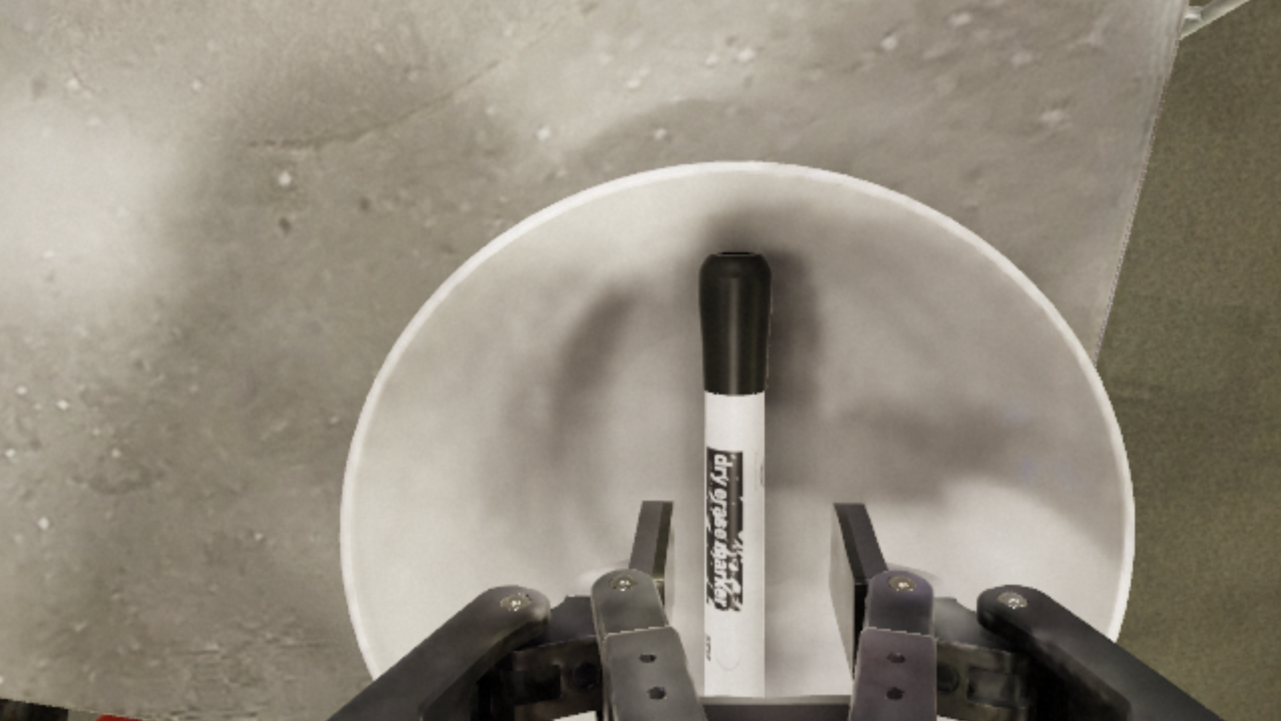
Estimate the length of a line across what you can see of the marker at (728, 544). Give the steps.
Actual size ≈ 1.5 cm
Edge pixels: (704, 544), (764, 544)
Size in pixels = 764 - 704 = 60 px
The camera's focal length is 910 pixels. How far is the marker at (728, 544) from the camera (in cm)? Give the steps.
Depth = focal length · actual size / size in pixels = 910 · 1.5 / 60 = 22.8 cm
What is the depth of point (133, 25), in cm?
24.1
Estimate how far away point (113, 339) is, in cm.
25.7
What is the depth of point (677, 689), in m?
0.130
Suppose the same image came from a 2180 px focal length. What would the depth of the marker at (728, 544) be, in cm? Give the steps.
Depth = focal length · actual size / size in pixels = 2180 · 1.5 / 60 = 54.5 cm
